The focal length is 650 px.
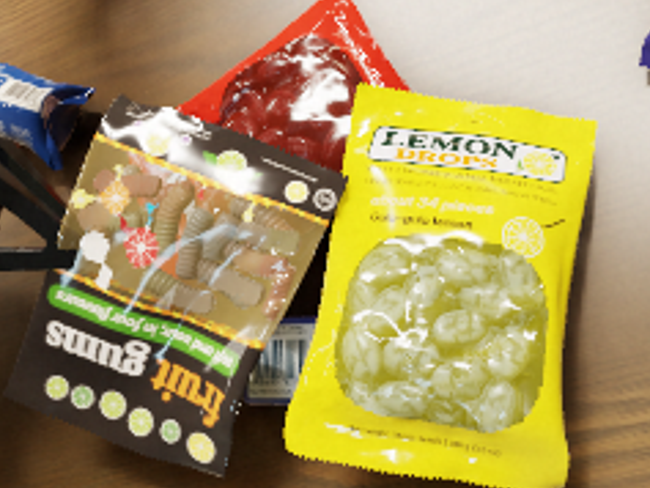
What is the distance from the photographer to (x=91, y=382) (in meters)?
0.315

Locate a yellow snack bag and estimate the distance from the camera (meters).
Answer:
(415, 346), 0.251 meters

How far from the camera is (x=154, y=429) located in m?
0.306

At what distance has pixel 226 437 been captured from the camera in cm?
28.5

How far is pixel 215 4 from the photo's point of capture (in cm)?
39.8

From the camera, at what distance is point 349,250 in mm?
278

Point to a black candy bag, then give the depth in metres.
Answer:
(168, 281), 0.296 metres

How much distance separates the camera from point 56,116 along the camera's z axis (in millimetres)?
406

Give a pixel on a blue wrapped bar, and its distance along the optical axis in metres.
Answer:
(17,91), 0.397 metres
